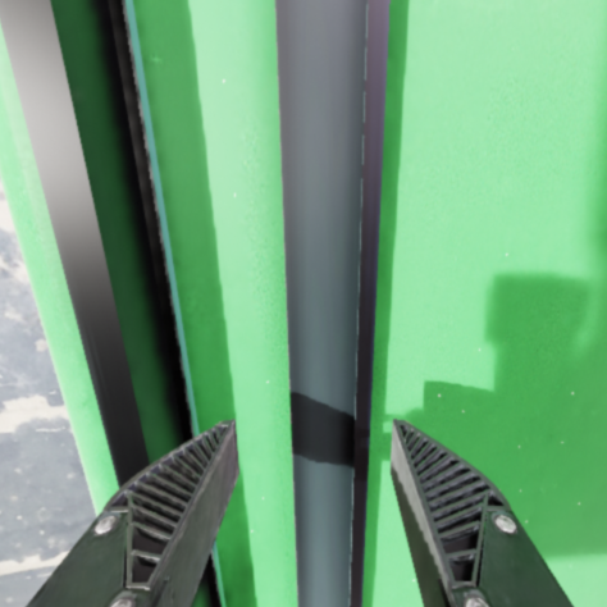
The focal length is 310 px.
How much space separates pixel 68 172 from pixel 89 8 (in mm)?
60

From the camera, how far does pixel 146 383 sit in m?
0.138

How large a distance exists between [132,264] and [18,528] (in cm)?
158.4

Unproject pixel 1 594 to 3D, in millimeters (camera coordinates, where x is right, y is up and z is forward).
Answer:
(-1109, -1086, 1197)

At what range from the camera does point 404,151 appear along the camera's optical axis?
155mm

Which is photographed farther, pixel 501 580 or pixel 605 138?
pixel 605 138

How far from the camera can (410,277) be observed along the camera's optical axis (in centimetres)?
17.1

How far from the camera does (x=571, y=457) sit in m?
0.216

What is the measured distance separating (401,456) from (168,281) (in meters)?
0.126

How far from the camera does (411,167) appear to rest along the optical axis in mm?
157

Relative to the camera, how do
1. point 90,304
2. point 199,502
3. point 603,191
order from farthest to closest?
point 603,191 → point 90,304 → point 199,502

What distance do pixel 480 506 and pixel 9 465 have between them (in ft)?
4.918

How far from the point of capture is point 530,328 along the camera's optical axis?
18.5 cm

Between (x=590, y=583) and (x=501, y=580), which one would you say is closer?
(x=501, y=580)

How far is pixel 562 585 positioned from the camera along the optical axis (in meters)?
0.252

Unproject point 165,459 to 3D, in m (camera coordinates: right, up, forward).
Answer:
(-0.045, -0.052, 0.104)

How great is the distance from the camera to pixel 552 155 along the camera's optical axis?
16.1 centimetres
